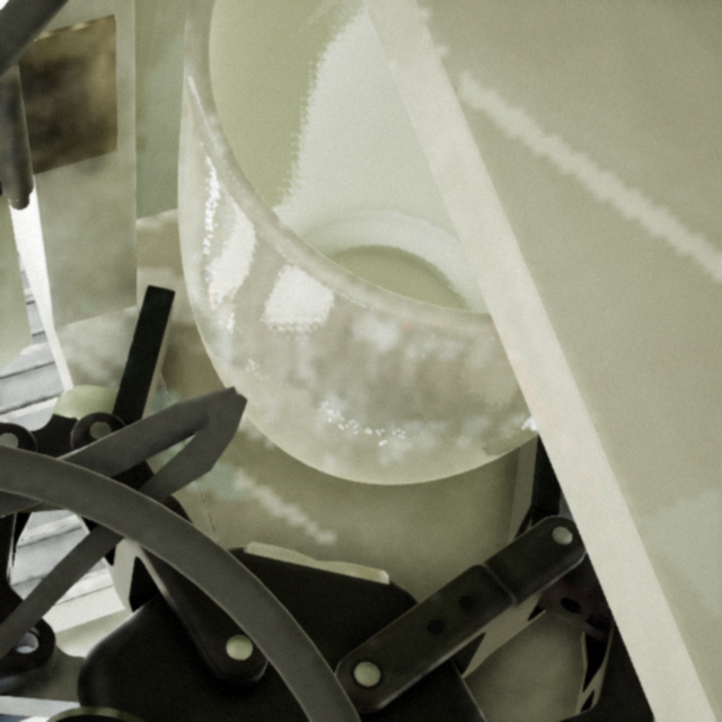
Prompt: Find the distance between the surface at column 17, row 113 and the surface at column 396, row 505.
Response: 15.1 cm

Prompt: What depth does the camera see the surface at column 618, row 15 at?
Response: 20.8 cm

Prompt: How far into the scene is the surface at column 17, row 113, counting from the camera?
Response: 29.4 cm

Prompt: Depth to the surface at column 178, row 637, please.
Response: 34.8 cm

